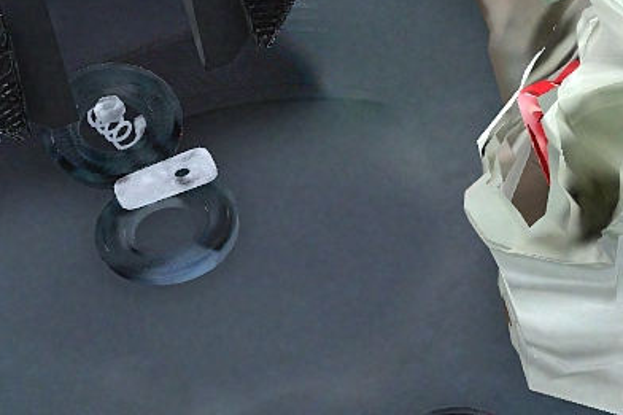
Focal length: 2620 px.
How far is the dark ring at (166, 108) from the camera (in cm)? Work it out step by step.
Real span ~ 4.8 cm
Edge pixels: (49, 155), (171, 89)
Span in pixels = sqrt((171 - 49)**2 + (155 - 89)**2) = 139 px
Depth = focal length * real span / span in pixels = 2620 * 4.8 / 139 = 90.5 cm
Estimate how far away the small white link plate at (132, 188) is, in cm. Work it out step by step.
Real span ~ 3.4 cm
Edge pixels: (117, 198), (212, 160)
Span in pixels = sqrt((212 - 117)**2 + (198 - 160)**2) = 102 px
Depth = focal length * real span / span in pixels = 2620 * 3.4 / 102 = 87.3 cm
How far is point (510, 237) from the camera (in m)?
0.742
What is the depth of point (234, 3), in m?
0.829
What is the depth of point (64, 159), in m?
0.877
